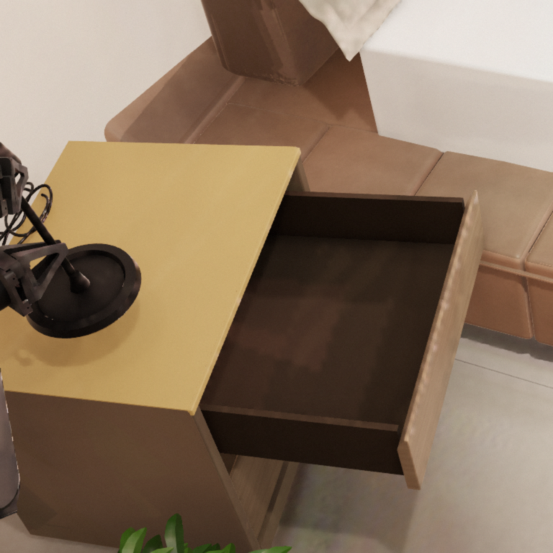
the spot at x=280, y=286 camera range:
2.00 meters.
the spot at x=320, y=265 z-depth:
2.01 meters.
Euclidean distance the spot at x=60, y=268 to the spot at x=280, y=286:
0.37 meters.
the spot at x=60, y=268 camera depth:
1.78 meters.
